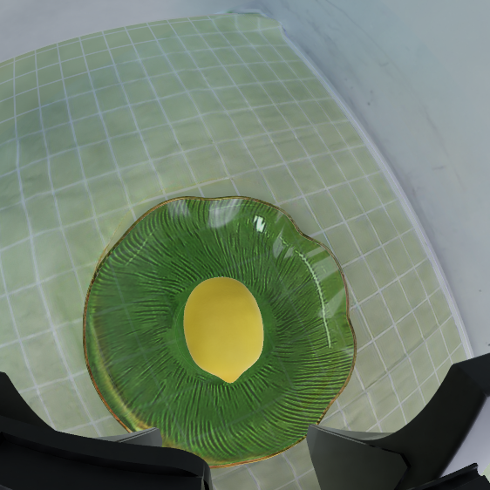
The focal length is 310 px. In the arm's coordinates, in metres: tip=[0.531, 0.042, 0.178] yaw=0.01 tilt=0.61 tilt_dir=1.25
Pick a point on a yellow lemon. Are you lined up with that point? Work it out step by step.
Yellow lemon: at (210, 334)
Going straight down, the gripper lands at: (205, 396)
Gap right in the image ≈ -0.001 m
Gap up in the image ≈ 0.054 m
Image right, in the arm's axes = (cos(yaw), sin(yaw)) = (cos(0.01), sin(0.01)) = (1.000, 0.010)
Image up, in the arm's axes = (-sin(yaw), cos(yaw)) = (-0.010, 1.000)
Move = gap right * image right + gap up * image up = -0.001 * (1.000, 0.010) + 0.054 * (-0.010, 1.000) = (-0.002, 0.054) m
Goal = tip + move = (0.531, 0.042) + (-0.002, 0.054) = (0.529, 0.096) m
Distance to move = sqrt((-0.002)^2 + 0.054^2) = 0.054 m
Lined up (within 0.02 m)? 0.054 >= 0.02, so no
